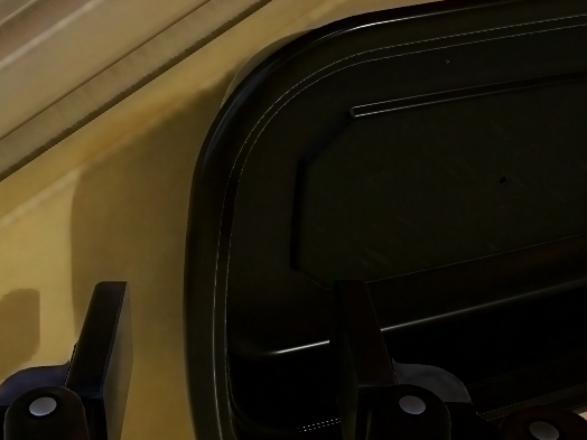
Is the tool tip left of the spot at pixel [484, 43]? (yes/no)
Yes
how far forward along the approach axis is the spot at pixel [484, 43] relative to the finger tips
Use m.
0.059
